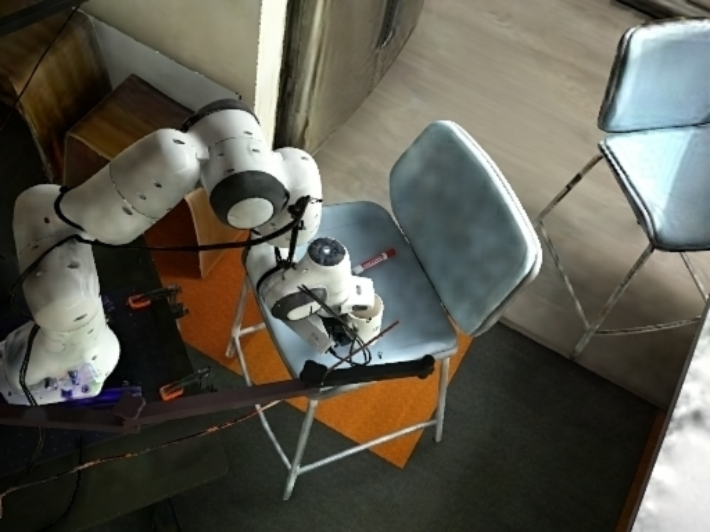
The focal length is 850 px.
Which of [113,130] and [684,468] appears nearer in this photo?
[684,468]

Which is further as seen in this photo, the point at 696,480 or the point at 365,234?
the point at 365,234

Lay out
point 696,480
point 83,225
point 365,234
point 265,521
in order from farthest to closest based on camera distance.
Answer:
point 265,521, point 365,234, point 696,480, point 83,225

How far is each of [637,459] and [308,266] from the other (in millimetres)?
1482

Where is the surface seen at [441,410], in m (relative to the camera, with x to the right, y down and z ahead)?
(0.236, 0.394, 2.298)

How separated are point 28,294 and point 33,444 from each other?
1.336 feet

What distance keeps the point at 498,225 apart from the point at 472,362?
0.890 m

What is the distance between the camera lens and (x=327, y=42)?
98.10 inches

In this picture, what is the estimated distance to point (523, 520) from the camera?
2.386 metres

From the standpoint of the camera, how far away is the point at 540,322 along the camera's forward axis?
2766 millimetres

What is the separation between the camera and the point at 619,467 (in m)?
2.520

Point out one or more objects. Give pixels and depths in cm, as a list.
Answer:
- blue chair [652,179]: 235.0 cm
- wooden furniture [57,183]: 268.7 cm

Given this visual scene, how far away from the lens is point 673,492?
144.4 cm

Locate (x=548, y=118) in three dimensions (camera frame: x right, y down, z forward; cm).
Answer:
(75.6, -57.7, 330.3)

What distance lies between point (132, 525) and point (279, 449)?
16.99 inches

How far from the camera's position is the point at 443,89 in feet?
10.850

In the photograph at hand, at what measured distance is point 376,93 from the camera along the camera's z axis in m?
3.241

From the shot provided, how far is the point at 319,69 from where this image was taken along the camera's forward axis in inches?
100.66
